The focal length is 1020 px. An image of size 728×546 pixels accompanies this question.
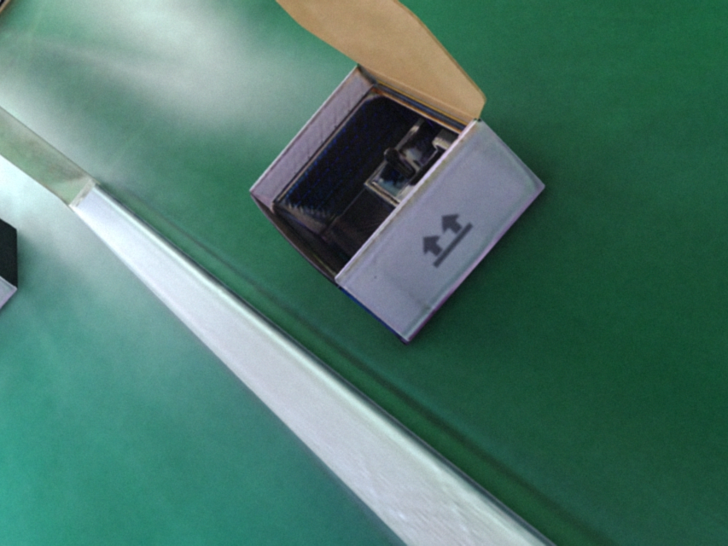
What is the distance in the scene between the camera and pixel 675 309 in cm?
44.0

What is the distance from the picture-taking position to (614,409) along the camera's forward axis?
1.414 ft

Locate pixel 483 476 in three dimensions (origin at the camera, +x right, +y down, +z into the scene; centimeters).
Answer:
(5.4, 9.1, 46.1)

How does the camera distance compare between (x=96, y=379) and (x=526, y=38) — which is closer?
(x=526, y=38)

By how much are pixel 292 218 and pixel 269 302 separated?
0.06 metres

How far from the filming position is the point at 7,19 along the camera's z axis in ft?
8.14

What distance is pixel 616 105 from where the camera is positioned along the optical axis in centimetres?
55.5

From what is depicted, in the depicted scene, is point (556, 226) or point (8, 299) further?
point (8, 299)

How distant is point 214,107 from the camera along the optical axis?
3.339 feet

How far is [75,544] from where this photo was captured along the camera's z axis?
675 mm

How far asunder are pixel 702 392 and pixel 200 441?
1.112 feet

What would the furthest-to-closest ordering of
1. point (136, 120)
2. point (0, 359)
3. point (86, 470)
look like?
point (136, 120), point (0, 359), point (86, 470)

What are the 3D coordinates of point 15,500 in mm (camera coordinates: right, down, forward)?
(-267, 174, 782)

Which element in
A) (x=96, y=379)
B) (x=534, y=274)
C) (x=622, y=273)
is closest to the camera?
(x=622, y=273)

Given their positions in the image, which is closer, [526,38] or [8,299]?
[526,38]

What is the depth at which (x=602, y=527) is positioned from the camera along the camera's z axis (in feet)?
1.31

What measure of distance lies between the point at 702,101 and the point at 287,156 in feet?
0.90

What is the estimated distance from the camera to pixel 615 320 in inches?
18.13

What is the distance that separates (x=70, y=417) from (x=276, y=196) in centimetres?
26.7

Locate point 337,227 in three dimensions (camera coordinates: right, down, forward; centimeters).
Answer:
(-1.8, -3.0, 68.3)

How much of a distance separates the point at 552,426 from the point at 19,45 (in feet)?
6.29

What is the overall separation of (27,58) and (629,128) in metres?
1.65

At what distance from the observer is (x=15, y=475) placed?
81.0 cm
